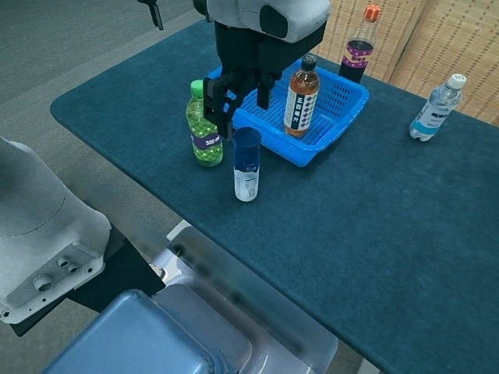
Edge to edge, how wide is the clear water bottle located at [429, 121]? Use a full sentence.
The breadth of the clear water bottle located at [429, 121] is about 2.2 inches.
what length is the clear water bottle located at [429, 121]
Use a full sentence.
At full length, the clear water bottle located at [429, 121] measures close to 5.5 inches.
